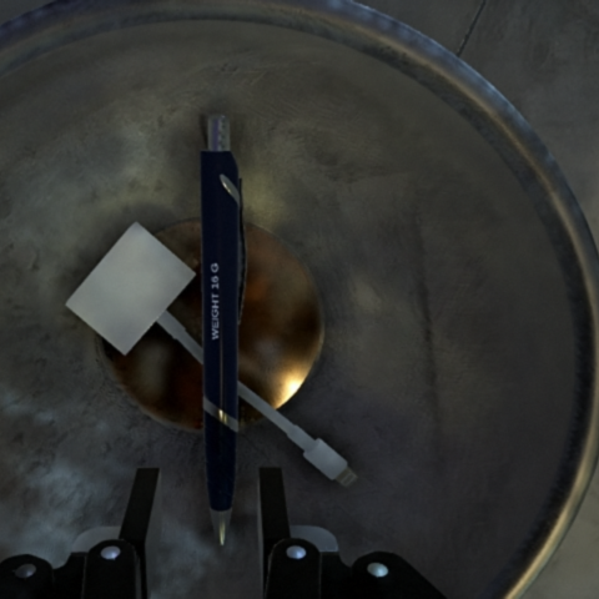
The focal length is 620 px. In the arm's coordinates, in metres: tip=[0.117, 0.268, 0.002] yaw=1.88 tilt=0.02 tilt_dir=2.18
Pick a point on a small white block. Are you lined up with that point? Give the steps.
Small white block: at (126, 290)
Spot straight below the gripper: (210, 472)
Offset right in the picture ≈ -0.027 m
Offset up in the picture ≈ 0.060 m
Picture right, in the arm's axes = (cos(yaw), sin(yaw)) = (cos(1.88), sin(1.88)) = (-0.304, 0.953)
Picture up, in the arm's axes = (-sin(yaw), cos(yaw)) = (-0.953, -0.304)
Move = offset right × picture right + offset up × picture up = -0.027 × (-0.304, 0.953) + 0.060 × (-0.953, -0.304) = (-0.049, -0.044) m
New position = tip + move = (0.117, 0.268) + (-0.049, -0.044) = (0.068, 0.224) m
Distance to move = √((-0.049)² + (-0.044)²) = 0.066 m
Lined up (within 0.02 m)? 0.066 ≥ 0.02, so no
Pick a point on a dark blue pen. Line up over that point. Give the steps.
Dark blue pen: at (222, 296)
Spot straight below the gripper: (210, 472)
Offset right in the picture ≈ 0.004 m
Offset up in the picture ≈ 0.062 m
Picture right, in the arm's axes = (cos(yaw), sin(yaw)) = (cos(1.88), sin(1.88)) = (-0.304, 0.953)
Picture up, in the arm's axes = (-sin(yaw), cos(yaw)) = (-0.953, -0.304)
Move = offset right × picture right + offset up × picture up = 0.004 × (-0.304, 0.953) + 0.062 × (-0.953, -0.304) = (-0.060, -0.015) m
New position = tip + move = (0.117, 0.268) + (-0.060, -0.015) = (0.057, 0.253) m
Distance to move = √((-0.060)² + (-0.015)²) = 0.062 m
Lined up before moving (within 0.02 m)? 0.062 ≥ 0.02, so no
